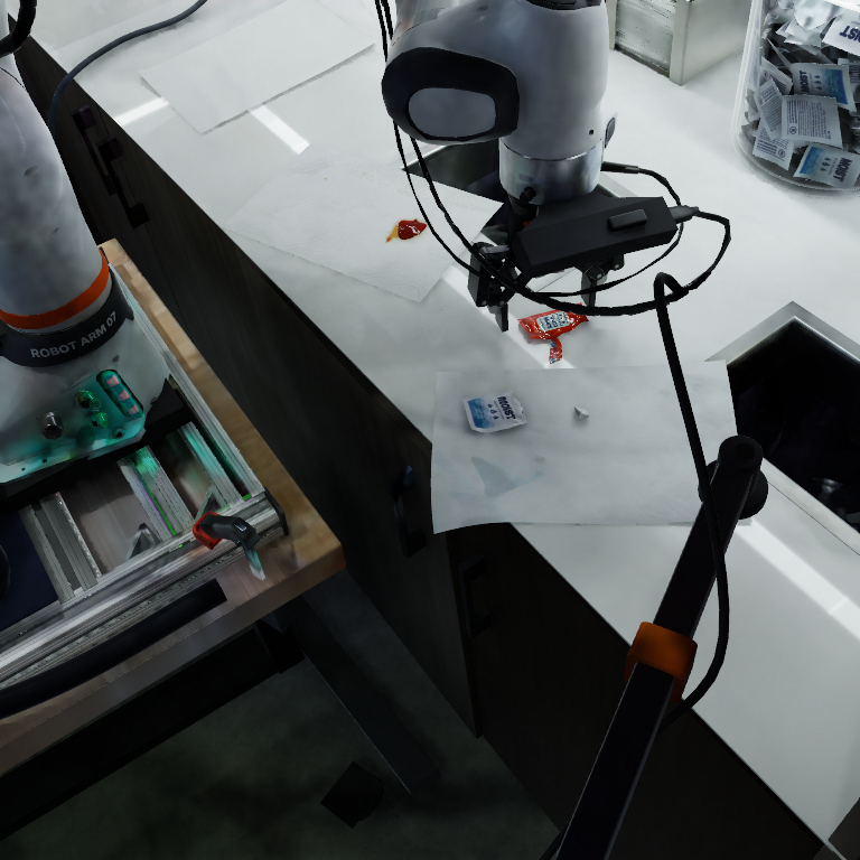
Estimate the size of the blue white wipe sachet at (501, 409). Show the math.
Real span: about 5.1 cm
Edge pixels: (468, 417), (520, 405)
Span in pixels = sqrt((520 - 468)^2 + (417 - 405)^2) = 53 px
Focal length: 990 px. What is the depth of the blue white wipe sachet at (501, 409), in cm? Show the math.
Distance from the camera = focal length * real span / span in pixels = 990 * 5.1 / 53 = 95.3 cm
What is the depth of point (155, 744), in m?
1.53
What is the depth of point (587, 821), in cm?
40.8
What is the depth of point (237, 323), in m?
1.41
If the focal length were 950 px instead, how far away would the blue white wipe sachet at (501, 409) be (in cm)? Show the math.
Distance from the camera = focal length * real span / span in pixels = 950 * 5.1 / 53 = 91.4 cm
